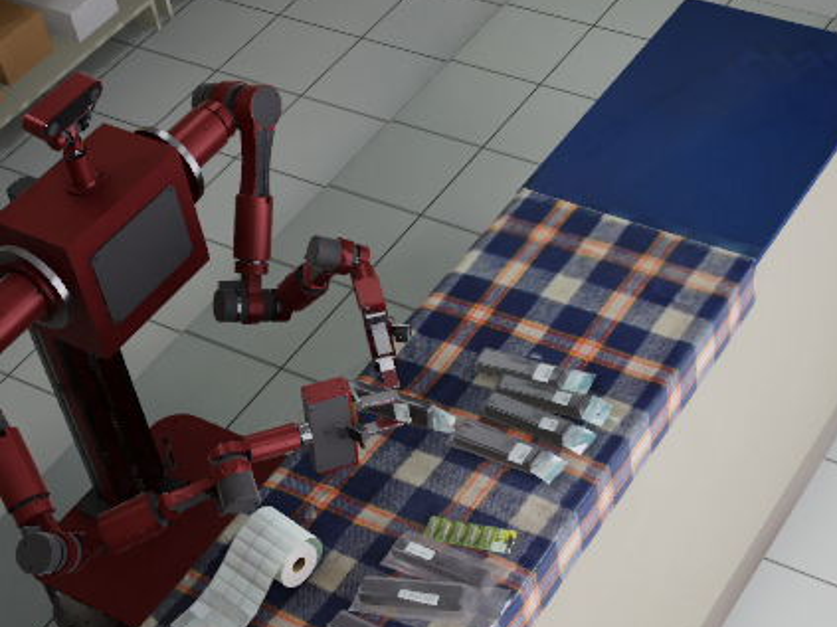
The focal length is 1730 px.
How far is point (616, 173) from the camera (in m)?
3.477
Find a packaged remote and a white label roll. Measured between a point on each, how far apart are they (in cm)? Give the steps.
Packaged remote: pixel (519, 388), depth ≈ 303.7 cm
White label roll: pixel (260, 562), depth ≈ 276.7 cm
Difference across the image ≈ 49.9 cm
Depth difference = 303.7 - 276.7 = 27.0 cm
Total distance = sqrt(difference across the image^2 + depth difference^2) = sqrt(49.9^2 + 27.0^2) = 56.7 cm
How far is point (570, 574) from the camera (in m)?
2.969
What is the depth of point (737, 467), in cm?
360.9
